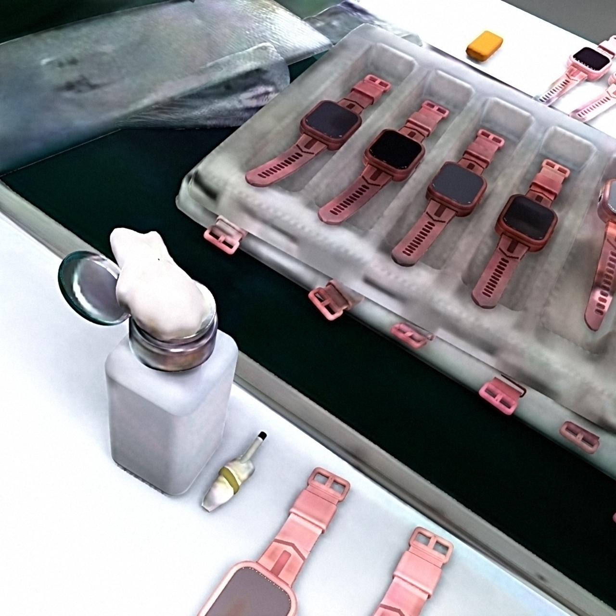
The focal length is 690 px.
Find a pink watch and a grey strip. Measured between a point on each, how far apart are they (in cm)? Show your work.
Pink watch: pixel (269, 579), depth ≈ 38.5 cm
Grey strip: pixel (281, 393), depth ≈ 46.0 cm
Offset across the image ≈ 9.4 cm
Depth offset = 46.0 - 38.5 = 7.5 cm
Distance = sqrt(offset across the image^2 + depth offset^2) = sqrt(9.4^2 + 7.5^2) = 12.0 cm
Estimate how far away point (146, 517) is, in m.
0.408
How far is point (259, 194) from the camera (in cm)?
50.8
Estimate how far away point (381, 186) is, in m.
0.561
